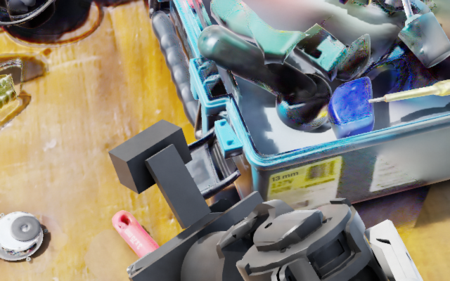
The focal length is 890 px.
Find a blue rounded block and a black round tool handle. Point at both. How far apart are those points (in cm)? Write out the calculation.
Blue rounded block: pixel (354, 112), depth ≈ 67.7 cm
Black round tool handle: pixel (241, 60), depth ≈ 67.6 cm
Offset across the image ≈ 9.5 cm
Depth offset = 67.7 − 67.6 = 0.1 cm
Straight-line distance = √(offset across the image² + depth offset²) = √(9.5² + 0.1²) = 9.5 cm
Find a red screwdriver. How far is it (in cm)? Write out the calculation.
Pixel: (126, 219)
Edges: (125, 240), (141, 227)
Apparent size = √((141 − 125)² + (240 − 227)²) = 21 px
Actual size ≈ 1.6 cm
Depth = focal length × actual size ÷ apparent size = 890 × 1.6 ÷ 21 = 67.8 cm
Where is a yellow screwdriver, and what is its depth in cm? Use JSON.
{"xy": [439, 88], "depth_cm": 69.9}
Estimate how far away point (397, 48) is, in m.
0.757
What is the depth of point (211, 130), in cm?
67.2
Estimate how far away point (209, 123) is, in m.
0.665
